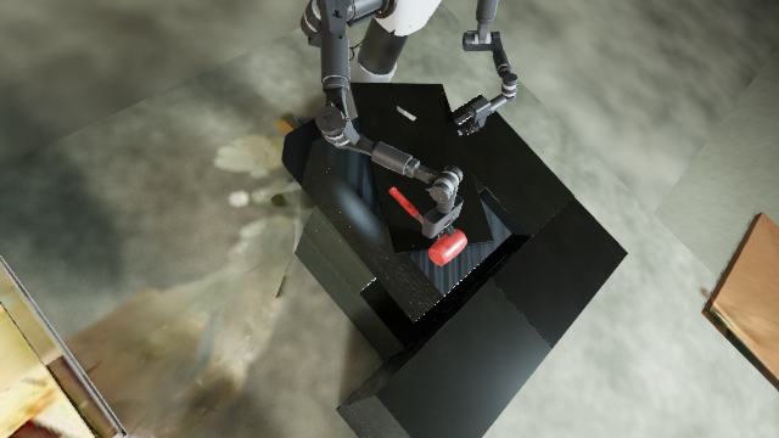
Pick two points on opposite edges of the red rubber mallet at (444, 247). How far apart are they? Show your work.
Real size ≈ 13.3 cm
Endpoints: (432, 260), (461, 231)
Apparent size = √((461 − 432)² + (260 − 231)²) = 41 px
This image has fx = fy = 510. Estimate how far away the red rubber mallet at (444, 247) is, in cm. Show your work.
Depth = focal length × real size ÷ apparent size = 510 × 13.3 ÷ 41 = 165.4 cm
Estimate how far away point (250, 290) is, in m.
2.381
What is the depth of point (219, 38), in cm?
293.2
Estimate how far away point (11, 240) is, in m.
2.151
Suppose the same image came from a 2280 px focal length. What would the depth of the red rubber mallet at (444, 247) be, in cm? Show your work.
Depth = focal length × real size ÷ apparent size = 2280 × 13.3 ÷ 41 = 739.6 cm
